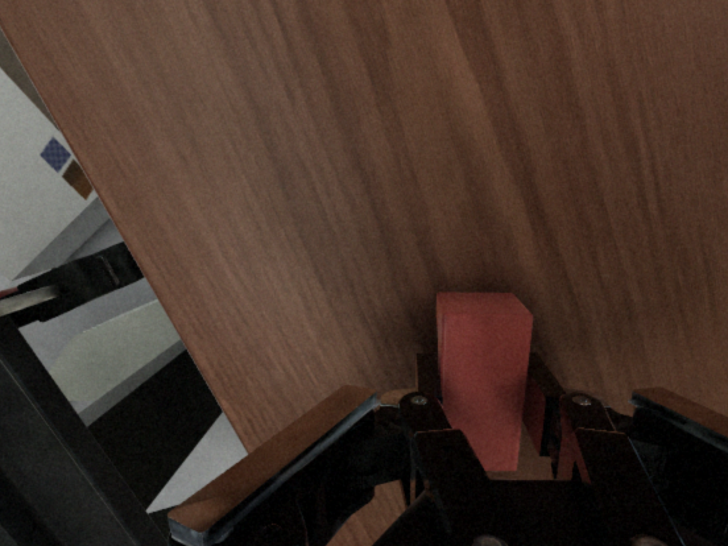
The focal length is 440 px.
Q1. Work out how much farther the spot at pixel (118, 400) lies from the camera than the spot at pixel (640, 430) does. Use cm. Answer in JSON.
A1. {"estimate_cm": 26.7}

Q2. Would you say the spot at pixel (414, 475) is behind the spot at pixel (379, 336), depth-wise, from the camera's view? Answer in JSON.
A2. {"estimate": false}

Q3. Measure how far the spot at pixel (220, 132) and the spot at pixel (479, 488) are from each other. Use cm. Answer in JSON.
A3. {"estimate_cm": 14.3}

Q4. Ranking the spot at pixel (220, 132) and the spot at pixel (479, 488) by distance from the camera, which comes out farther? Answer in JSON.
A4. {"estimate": "spot at pixel (220, 132)"}

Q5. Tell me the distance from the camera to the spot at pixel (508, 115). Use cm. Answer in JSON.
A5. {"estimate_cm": 15.4}

